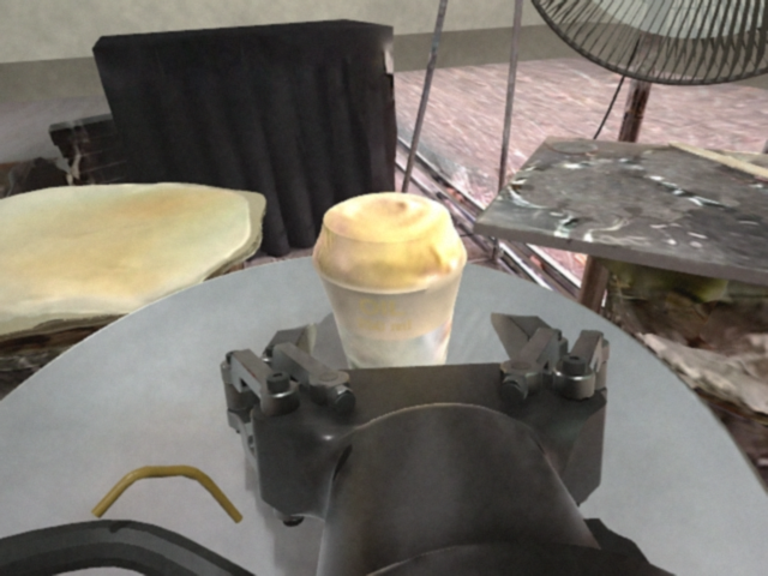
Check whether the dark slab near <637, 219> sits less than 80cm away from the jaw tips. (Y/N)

Y

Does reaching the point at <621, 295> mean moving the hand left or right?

right

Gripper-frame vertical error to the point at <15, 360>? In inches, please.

down 3.5in

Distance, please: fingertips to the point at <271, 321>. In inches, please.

~4.8in

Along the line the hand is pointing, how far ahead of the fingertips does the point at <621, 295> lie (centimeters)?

~29.0cm

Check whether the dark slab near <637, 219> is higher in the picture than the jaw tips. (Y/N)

Y

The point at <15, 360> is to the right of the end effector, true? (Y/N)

N

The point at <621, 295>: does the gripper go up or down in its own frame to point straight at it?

down

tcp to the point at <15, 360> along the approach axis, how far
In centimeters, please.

~17.3cm

